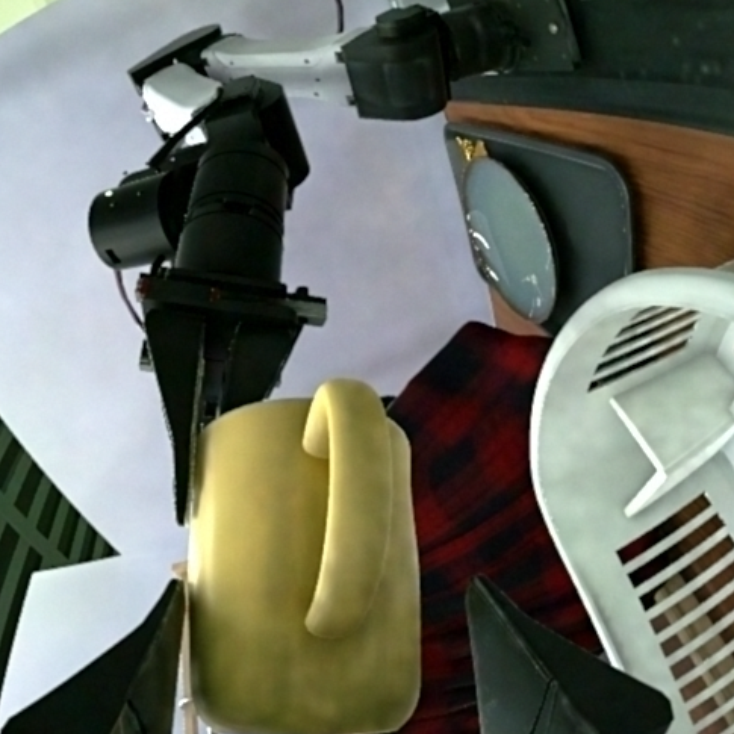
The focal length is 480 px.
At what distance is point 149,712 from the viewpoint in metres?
0.087

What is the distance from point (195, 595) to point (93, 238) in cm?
22.6

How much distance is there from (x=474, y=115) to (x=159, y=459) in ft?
2.635

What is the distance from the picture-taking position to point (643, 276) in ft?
0.505

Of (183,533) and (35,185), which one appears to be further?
(183,533)

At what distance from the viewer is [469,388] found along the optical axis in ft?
1.328

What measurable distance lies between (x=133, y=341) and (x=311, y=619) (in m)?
0.728

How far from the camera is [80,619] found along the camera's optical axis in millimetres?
865

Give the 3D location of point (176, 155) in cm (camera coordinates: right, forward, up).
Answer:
(-12.1, 26.7, 13.5)

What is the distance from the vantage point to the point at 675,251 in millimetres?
314

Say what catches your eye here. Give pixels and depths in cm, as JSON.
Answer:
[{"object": "blue grey plate", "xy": [518, 226], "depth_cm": 54.3}, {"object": "white dish drainer", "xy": [701, 433], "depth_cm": 27.7}]

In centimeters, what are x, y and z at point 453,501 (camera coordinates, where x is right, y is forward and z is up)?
(7.2, 38.0, -11.1)

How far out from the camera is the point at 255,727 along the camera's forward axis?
94mm

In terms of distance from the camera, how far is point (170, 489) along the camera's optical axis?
90.6 cm

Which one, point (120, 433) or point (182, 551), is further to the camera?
point (182, 551)

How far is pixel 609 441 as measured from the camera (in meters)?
0.347

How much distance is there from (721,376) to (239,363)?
1.109 ft

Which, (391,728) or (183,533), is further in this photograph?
(183,533)
